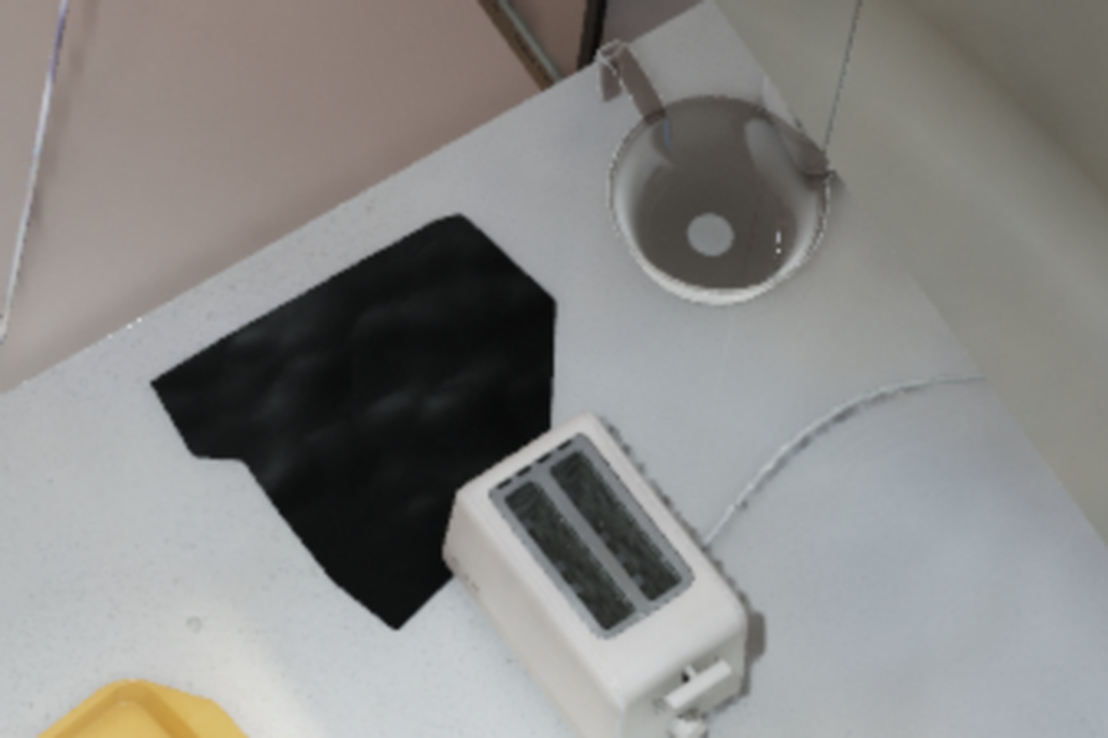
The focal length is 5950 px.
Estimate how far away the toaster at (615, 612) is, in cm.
454.7
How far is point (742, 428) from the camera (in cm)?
463.0
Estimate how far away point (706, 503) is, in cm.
460.5
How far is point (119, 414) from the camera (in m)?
4.578
